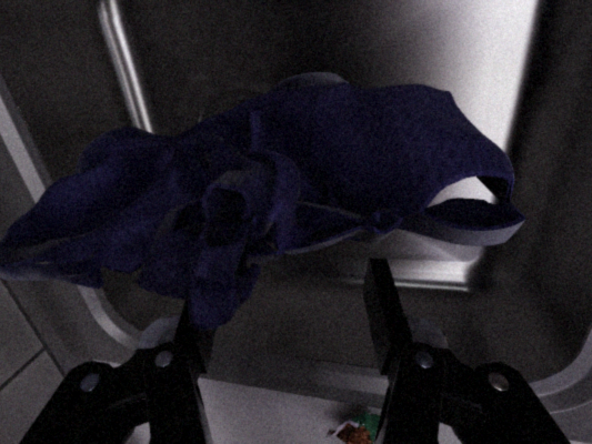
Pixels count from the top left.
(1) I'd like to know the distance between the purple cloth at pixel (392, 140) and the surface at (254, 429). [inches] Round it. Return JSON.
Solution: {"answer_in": 16}
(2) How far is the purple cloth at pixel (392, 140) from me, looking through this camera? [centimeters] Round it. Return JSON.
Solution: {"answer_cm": 13}
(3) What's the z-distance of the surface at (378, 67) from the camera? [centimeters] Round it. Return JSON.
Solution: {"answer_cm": 29}
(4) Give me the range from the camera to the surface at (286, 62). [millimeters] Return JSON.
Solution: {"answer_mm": 309}
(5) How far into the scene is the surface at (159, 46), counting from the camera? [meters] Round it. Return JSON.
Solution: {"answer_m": 0.33}
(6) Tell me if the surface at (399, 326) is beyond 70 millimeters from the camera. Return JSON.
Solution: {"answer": true}
